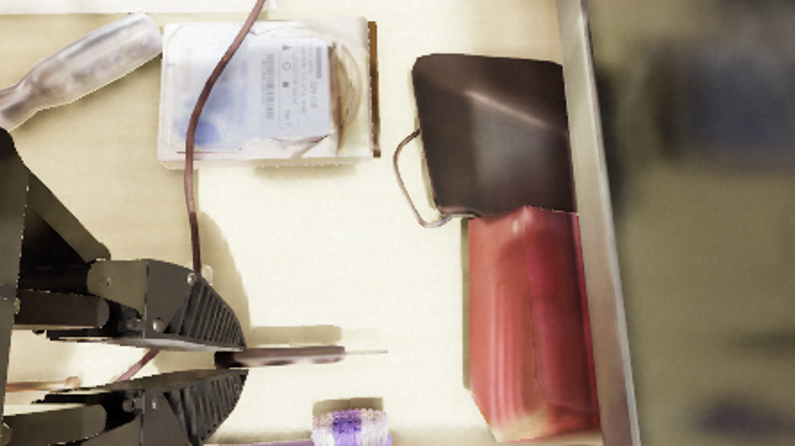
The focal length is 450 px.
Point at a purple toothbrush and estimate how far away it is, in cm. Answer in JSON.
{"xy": [370, 436], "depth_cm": 18.0}
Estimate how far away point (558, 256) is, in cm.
17.9
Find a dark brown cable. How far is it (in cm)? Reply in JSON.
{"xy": [186, 182], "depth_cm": 19.9}
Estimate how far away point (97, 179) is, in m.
0.213
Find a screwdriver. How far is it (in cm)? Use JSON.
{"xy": [34, 90], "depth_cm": 20.4}
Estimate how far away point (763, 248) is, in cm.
9.4
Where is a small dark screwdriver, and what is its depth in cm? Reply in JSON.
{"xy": [334, 352], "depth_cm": 17.8}
